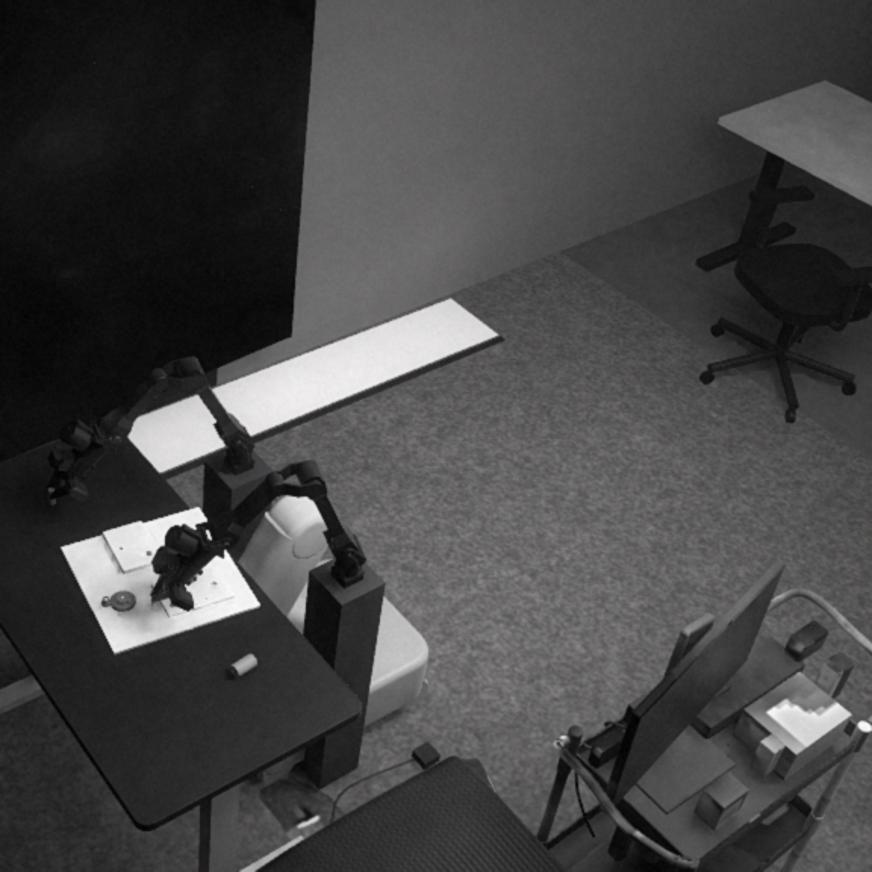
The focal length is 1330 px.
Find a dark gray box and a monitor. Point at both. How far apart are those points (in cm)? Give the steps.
Dark gray box: pixel (715, 807), depth: about 285.7 cm
Monitor: pixel (660, 725), depth: about 276.2 cm
Difference across the image: about 24.1 cm
Depth difference = 285.7 - 276.2 = 9.5 cm
Distance = sqrt(difference across the image^2 + depth difference^2) = sqrt(24.1^2 + 9.5^2) = 25.9 cm
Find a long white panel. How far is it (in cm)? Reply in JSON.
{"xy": [295, 391], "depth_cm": 523.4}
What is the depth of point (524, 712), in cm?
411.1
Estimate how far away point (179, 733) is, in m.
2.997
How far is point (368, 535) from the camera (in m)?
4.655
